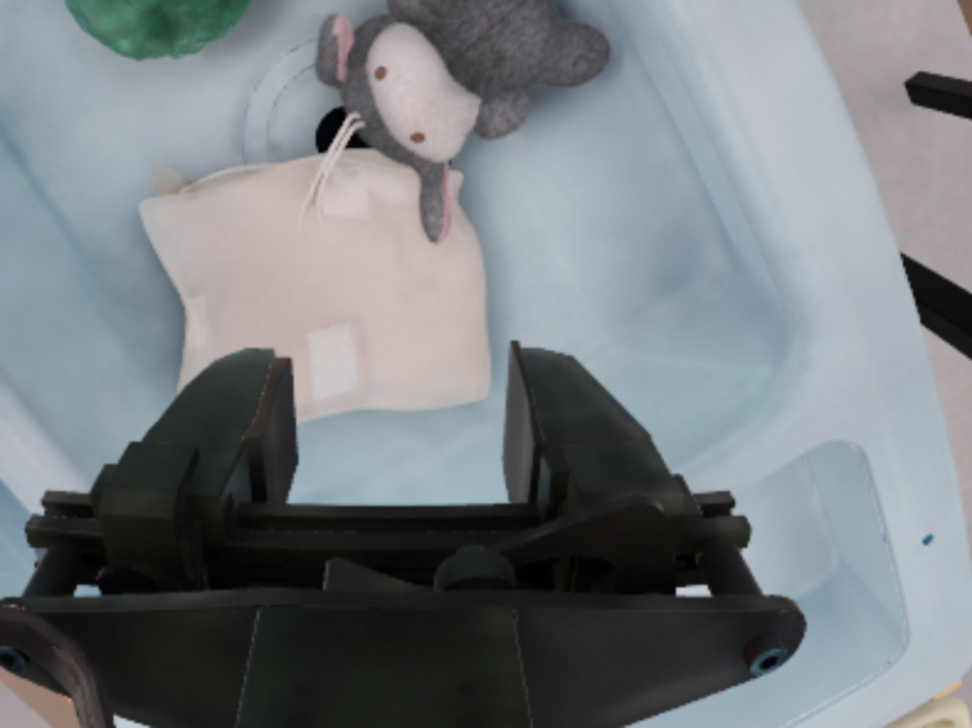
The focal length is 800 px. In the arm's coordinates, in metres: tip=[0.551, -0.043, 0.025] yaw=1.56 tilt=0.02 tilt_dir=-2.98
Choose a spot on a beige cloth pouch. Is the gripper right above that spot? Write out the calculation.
Beige cloth pouch: pixel (354, 287)
Going straight down, the gripper lands at: (391, 284)
Gap right in the image ~ -0.009 m
Gap up in the image ~ -0.001 m
Image right, in the arm's axes = (cos(yaw), sin(yaw)) = (cos(1.56), sin(1.56)) = (0.011, 1.000)
Image up, in the arm's axes = (-sin(yaw), cos(yaw)) = (-1.000, 0.011)
Move = gap right * image right + gap up * image up = -0.009 * (0.011, 1.000) + (-0.001) * (-1.000, 0.011) = (0.001, -0.009) m
Goal = tip + move = (0.551, -0.043) + (0.001, -0.009) = (0.552, -0.052) m
Length of the move = sqrt(0.001**2 + (-0.009)**2) = 0.009 m
Lined up (within 0.02 m)? 0.009 < 0.02, so yes
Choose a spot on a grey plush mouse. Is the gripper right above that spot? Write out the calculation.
Grey plush mouse: pixel (388, 72)
Going straight down, the gripper lands at: (391, 284)
Gap right in the image ~ 0.000 m
Gap up in the image ~ 0.054 m
Image right, in the arm's axes = (cos(yaw), sin(yaw)) = (cos(1.56), sin(1.56)) = (0.011, 1.000)
Image up, in the arm's axes = (-sin(yaw), cos(yaw)) = (-1.000, 0.011)
Move = gap right * image right + gap up * image up = 0.000 * (0.011, 1.000) + 0.054 * (-1.000, 0.011) = (-0.054, 0.001) m
Goal = tip + move = (0.551, -0.043) + (-0.054, 0.001) = (0.497, -0.042) m
Length of the move = sqrt((-0.054)**2 + 0.001**2) = 0.054 m
Lined up (within 0.02 m)? 0.054 >= 0.02, so no
